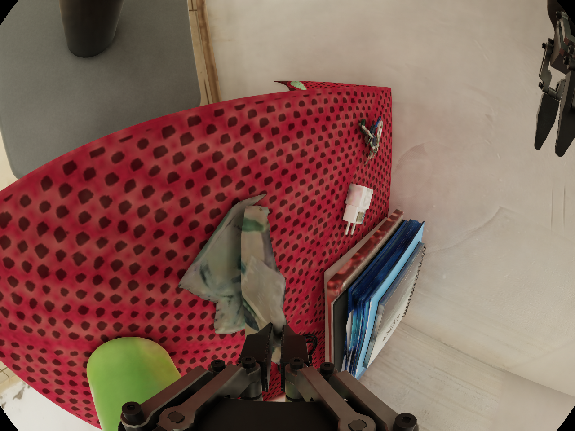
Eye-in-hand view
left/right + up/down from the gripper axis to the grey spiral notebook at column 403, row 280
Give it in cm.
The in-plane displacement from the gripper axis to the grey spiral notebook at column 403, row 280 amounts to 19.0 cm to the right and 2.7 cm down.
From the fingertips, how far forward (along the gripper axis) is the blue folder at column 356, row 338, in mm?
Counting only the direction the gripper points, the blue folder at column 356, row 338 is ahead of the jaw tips by 179 mm.
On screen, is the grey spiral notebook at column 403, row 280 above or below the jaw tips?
The grey spiral notebook at column 403, row 280 appears above the jaw tips in the image.
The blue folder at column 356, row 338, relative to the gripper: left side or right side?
Aligning the TCP with the blue folder at column 356, row 338 requires a shift to the right.
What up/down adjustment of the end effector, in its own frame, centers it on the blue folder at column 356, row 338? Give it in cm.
For the arm to point straight at the blue folder at column 356, row 338, its up/down shift in the tool frame is 12.2 cm down.
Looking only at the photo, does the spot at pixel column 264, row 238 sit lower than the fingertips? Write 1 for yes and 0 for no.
0.
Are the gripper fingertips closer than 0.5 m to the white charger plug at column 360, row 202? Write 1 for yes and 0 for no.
1
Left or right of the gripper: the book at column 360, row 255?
With the gripper as reference, the book at column 360, row 255 sits to the right.
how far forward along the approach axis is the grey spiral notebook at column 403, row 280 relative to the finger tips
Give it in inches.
The forward offset of the grey spiral notebook at column 403, row 280 from the gripper's fingertips along the tool axis is 7.0 in.
